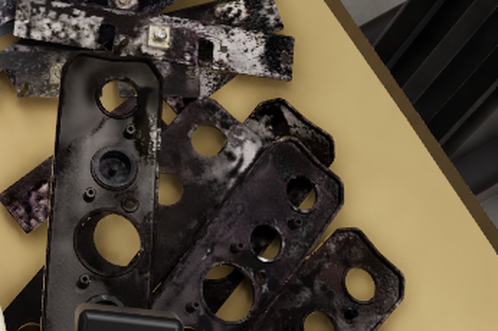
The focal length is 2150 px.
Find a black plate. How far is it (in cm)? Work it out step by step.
Pixel: (238, 223)
Opposite edges: (214, 215), (292, 275)
Size in pixels = √((292 − 214)² + (275 − 215)²) = 98 px
Actual size ≈ 5.1 cm
Distance from the camera = focal length × actual size / size in pixels = 2150 × 5.1 / 98 = 111.9 cm
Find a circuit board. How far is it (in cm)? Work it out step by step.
Pixel: (272, 49)
Opposite edges: (16, 13), (293, 59)
Size in pixels = √((293 − 16)² + (59 − 13)²) = 281 px
Actual size ≈ 15.2 cm
Distance from the camera = focal length × actual size / size in pixels = 2150 × 15.2 / 281 = 116.3 cm
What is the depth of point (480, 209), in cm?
114.7
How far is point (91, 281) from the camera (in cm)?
99.7
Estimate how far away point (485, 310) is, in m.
1.12
